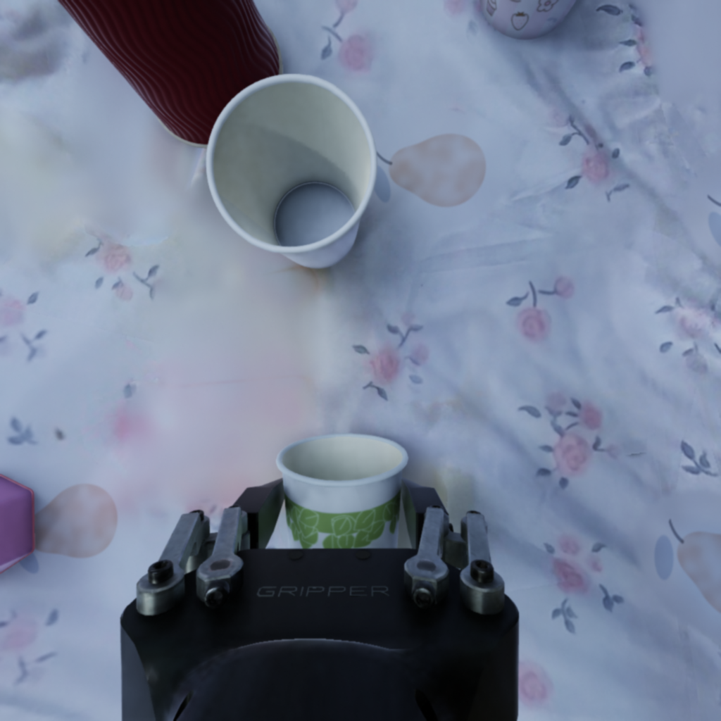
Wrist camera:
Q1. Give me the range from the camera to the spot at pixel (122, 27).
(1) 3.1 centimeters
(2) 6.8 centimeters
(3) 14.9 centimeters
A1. (3)

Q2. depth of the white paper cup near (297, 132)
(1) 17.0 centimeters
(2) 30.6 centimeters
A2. (1)

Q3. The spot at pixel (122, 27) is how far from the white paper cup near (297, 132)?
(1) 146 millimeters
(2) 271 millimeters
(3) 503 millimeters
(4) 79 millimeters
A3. (4)

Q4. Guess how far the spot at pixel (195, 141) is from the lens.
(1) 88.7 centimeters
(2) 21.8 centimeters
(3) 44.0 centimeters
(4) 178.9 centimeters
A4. (2)

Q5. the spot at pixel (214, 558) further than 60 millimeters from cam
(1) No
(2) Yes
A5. (2)

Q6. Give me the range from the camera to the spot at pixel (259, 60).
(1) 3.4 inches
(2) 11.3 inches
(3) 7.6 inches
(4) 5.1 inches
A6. (3)

